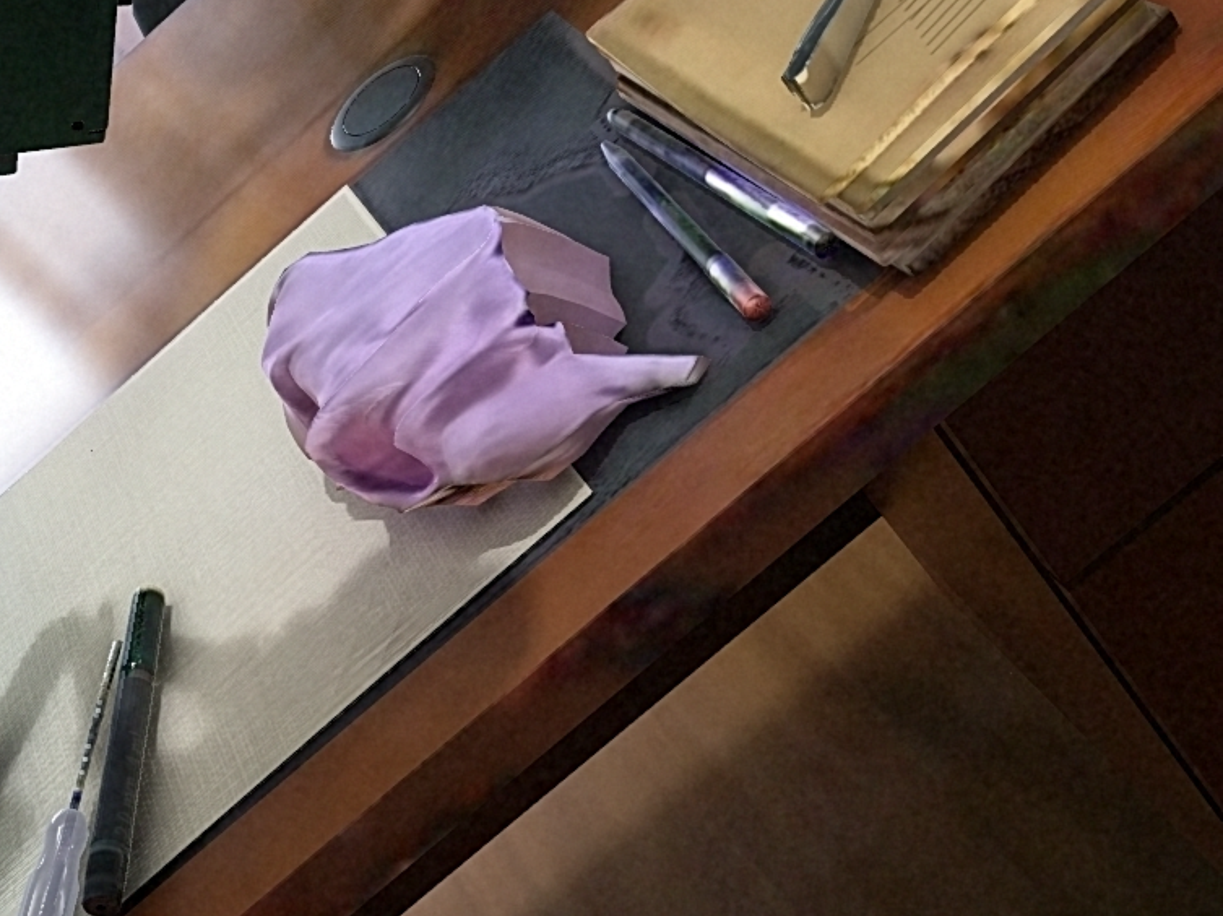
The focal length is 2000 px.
Do you know how wide the purple cloth @ (488, 309) is?
A: 6.6 centimeters B: 12.9 centimeters
-> B
what is distance of the pale lavender handled screwdriver @ (38, 915) to the camera
A: 44.6 centimeters B: 69.1 centimeters
-> B
